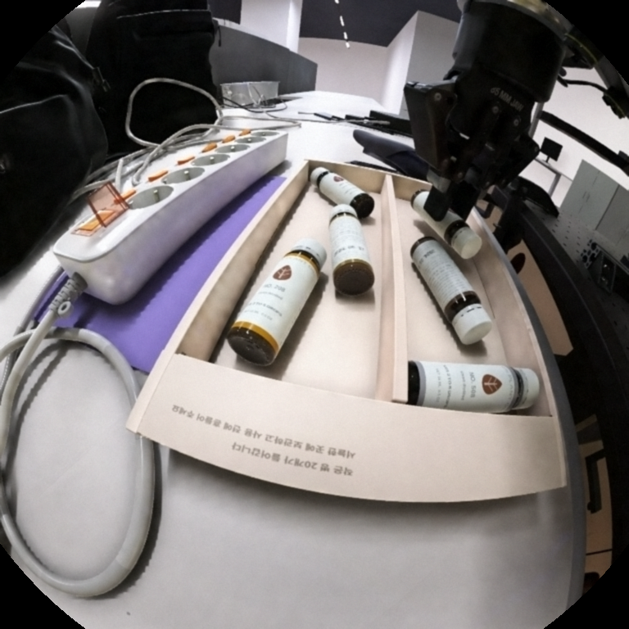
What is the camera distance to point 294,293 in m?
0.127

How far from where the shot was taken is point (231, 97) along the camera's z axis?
881mm

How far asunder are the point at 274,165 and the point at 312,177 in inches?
3.49

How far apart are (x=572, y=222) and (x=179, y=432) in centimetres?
57.8

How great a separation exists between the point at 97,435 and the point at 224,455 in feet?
0.271

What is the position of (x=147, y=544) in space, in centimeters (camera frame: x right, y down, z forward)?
(-6.9, 9.5, 6.6)

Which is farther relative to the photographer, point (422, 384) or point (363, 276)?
point (363, 276)

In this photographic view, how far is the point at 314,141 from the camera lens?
0.436m

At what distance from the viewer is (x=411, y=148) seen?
25.7 centimetres

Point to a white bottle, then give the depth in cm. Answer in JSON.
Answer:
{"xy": [450, 235], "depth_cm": 18.1}

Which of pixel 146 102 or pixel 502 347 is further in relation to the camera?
pixel 146 102

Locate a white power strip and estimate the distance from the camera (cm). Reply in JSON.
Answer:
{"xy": [164, 223], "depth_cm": 15.3}

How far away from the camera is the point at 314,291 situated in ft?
0.518

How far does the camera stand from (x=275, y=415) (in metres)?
0.084

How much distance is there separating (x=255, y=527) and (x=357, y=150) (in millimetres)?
517

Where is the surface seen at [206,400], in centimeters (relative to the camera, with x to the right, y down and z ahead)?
(-3.7, 3.0, 8.4)

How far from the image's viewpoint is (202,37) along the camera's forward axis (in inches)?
12.38

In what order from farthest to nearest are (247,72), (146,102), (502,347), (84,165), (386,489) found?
(247,72)
(146,102)
(84,165)
(502,347)
(386,489)

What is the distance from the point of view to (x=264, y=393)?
3.48 inches

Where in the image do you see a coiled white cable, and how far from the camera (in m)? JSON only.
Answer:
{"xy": [142, 443], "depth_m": 0.087}
